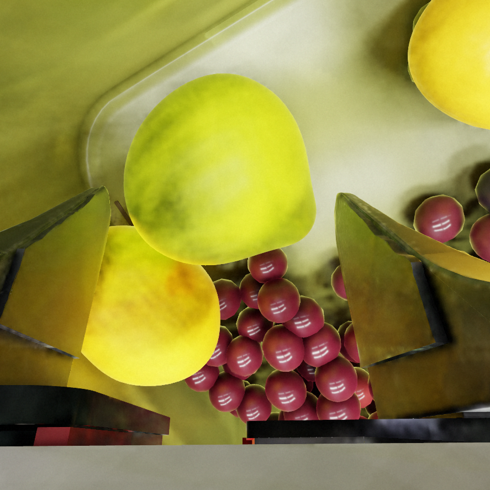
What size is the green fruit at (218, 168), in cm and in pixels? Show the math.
Actual span ~ 6.3 cm
Opposite edges: (124, 196), (304, 143)
Apparent span = sqrt((304 - 124)**2 + (196 - 143)**2) = 188 px
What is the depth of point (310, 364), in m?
0.204
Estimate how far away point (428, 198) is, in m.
0.187
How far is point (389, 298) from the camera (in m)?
0.103
